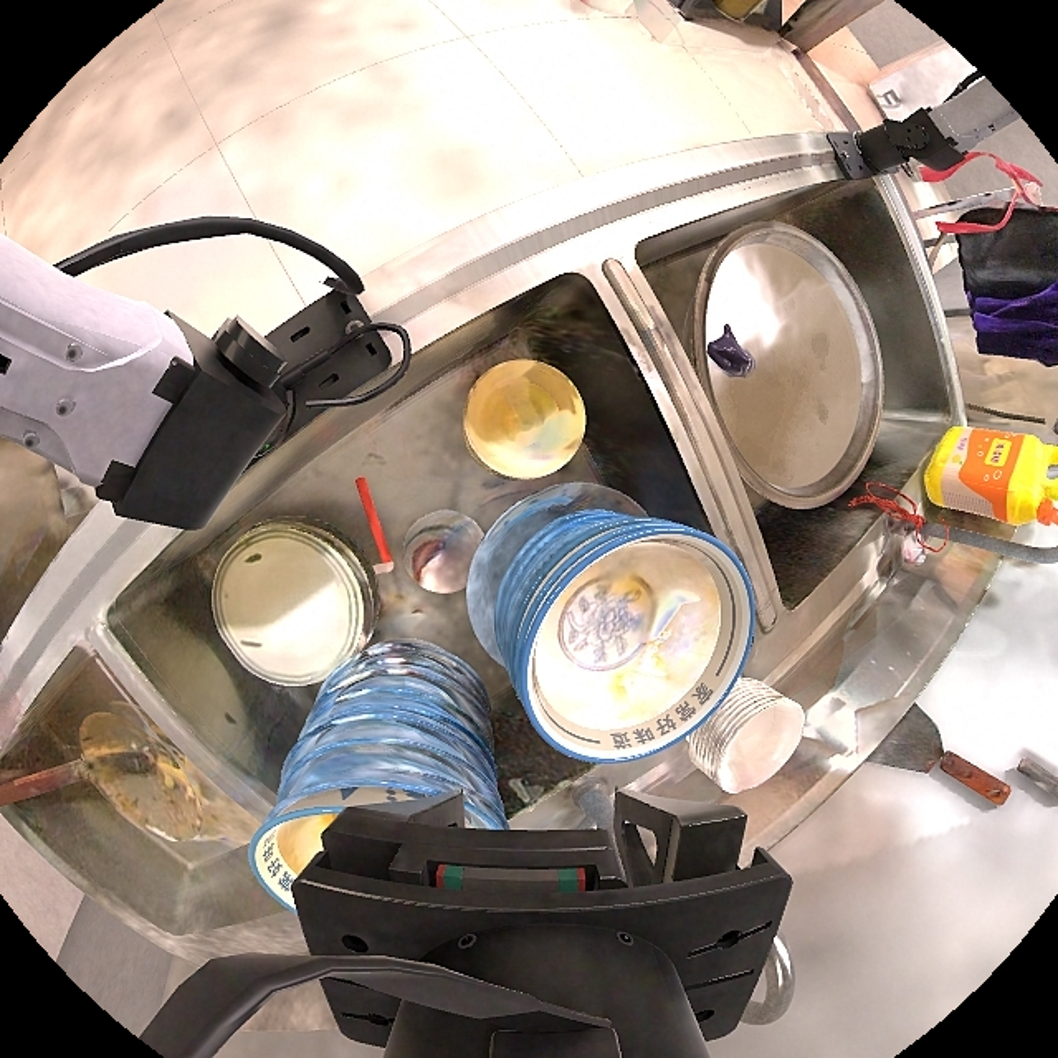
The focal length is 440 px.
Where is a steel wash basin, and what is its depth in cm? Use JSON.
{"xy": [792, 424], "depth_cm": 51.1}
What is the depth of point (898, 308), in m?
0.463
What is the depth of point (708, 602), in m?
0.367
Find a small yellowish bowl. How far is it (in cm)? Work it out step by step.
Location: (529, 415)
Edges: (481, 376), (566, 461)
Size in pixels = √((566 − 481)² + (461 − 376)²) = 120 px
Physical size ≈ 11.3 cm
Distance = focal length × physical size ÷ size in pixels = 440 × 11.3 ÷ 120 = 41.4 cm
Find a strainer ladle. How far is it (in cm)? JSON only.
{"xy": [156, 795], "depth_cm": 43.1}
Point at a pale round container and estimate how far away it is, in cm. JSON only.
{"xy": [313, 615], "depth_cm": 44.4}
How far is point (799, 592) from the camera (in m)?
0.445
